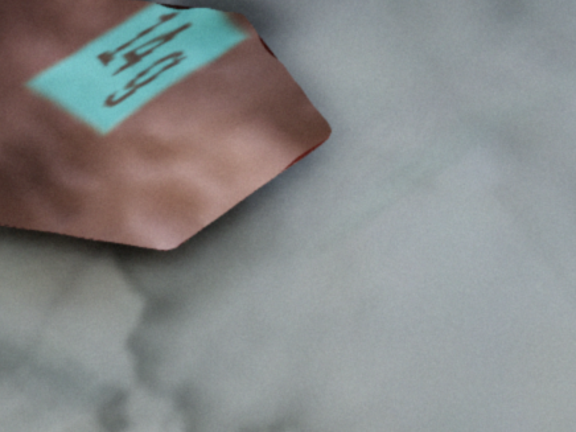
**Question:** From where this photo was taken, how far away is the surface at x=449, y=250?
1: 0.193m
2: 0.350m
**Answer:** 1: 0.193m

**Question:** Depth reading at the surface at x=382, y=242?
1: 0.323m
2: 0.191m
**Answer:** 2: 0.191m

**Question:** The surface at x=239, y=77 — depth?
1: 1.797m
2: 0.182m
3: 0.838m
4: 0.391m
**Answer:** 2: 0.182m

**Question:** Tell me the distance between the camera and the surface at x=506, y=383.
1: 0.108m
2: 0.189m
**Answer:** 2: 0.189m

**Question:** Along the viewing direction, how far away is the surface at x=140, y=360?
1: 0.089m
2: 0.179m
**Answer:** 2: 0.179m

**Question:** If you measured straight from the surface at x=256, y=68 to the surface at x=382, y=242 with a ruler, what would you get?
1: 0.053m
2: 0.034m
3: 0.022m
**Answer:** 2: 0.034m

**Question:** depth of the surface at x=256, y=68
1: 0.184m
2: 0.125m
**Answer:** 1: 0.184m

